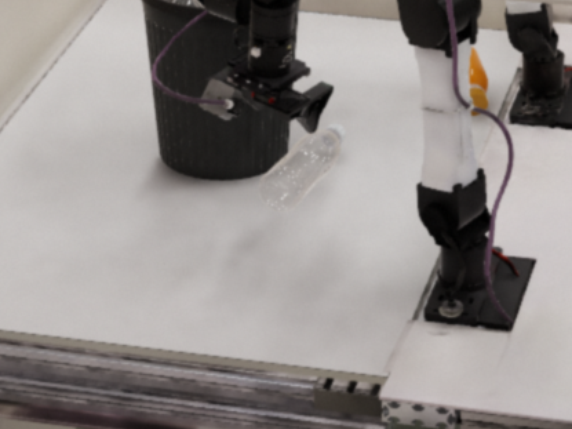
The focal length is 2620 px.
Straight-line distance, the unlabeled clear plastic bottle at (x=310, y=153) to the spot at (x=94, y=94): 0.46 meters.
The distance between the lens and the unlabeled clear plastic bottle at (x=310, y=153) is 3.65 meters.
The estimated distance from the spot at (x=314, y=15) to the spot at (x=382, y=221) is 0.73 meters.
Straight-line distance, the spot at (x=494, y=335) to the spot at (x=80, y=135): 0.82 meters.
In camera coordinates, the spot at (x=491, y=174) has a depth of 3.72 meters.
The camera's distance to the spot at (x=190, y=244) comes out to 3.54 meters.
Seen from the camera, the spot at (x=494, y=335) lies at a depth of 3.31 meters.
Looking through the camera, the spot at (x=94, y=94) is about 3.97 meters away.
